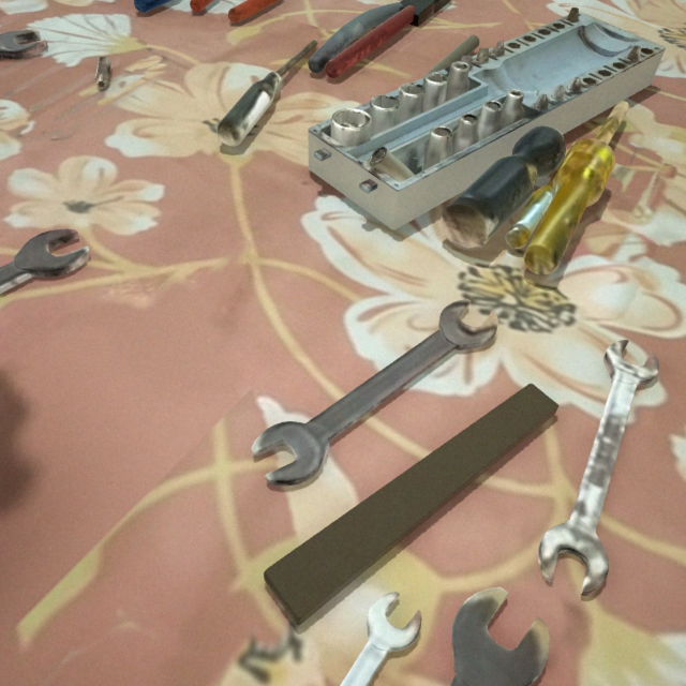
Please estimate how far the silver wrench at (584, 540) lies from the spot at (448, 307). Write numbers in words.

ten centimetres

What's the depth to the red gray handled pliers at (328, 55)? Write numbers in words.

thirty-seven centimetres

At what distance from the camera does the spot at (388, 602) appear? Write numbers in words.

eighteen centimetres

